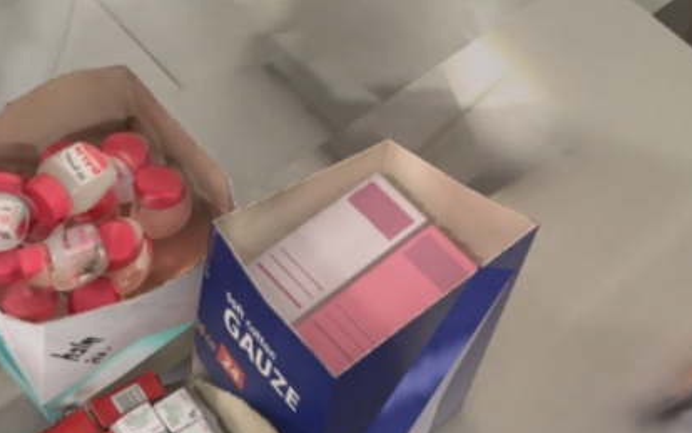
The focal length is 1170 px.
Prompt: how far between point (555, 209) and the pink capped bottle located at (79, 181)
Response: That's roughly 42.9 centimetres.

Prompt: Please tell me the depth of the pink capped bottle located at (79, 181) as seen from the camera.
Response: About 71.7 centimetres.

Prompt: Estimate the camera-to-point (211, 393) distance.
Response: About 75.4 centimetres from the camera.

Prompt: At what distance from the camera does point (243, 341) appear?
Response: Point (243, 341) sits about 67.2 centimetres away.

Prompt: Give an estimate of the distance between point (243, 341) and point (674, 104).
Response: Approximately 54.7 centimetres.

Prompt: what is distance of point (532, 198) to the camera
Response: That's 98.4 centimetres.

